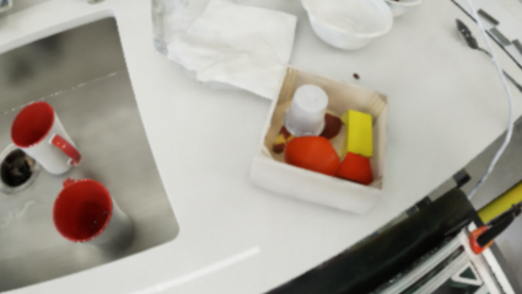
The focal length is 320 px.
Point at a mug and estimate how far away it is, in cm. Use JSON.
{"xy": [44, 131], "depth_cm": 47.9}
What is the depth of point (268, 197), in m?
0.336
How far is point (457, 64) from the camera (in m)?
0.523
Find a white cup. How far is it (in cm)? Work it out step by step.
Pixel: (310, 108)
Edge pixels: (287, 108), (325, 113)
Size in pixels = sqrt((325 - 287)^2 + (113 - 108)^2) = 38 px
Actual size ≈ 4.4 cm
Depth = focal length * actual size / size in pixels = 320 * 4.4 / 38 = 37.1 cm
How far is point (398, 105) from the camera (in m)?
0.441
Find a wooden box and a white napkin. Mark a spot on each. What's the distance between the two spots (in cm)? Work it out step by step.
Wooden box: at (349, 192), depth ≈ 29.9 cm
White napkin: at (216, 52), depth ≈ 39.9 cm
Difference in the image plane ≈ 20.9 cm
Depth difference = 39.9 - 29.9 = 10.0 cm
Total distance = sqrt(difference in the image plane^2 + depth difference^2) = sqrt(20.9^2 + 10.0^2) = 23.2 cm
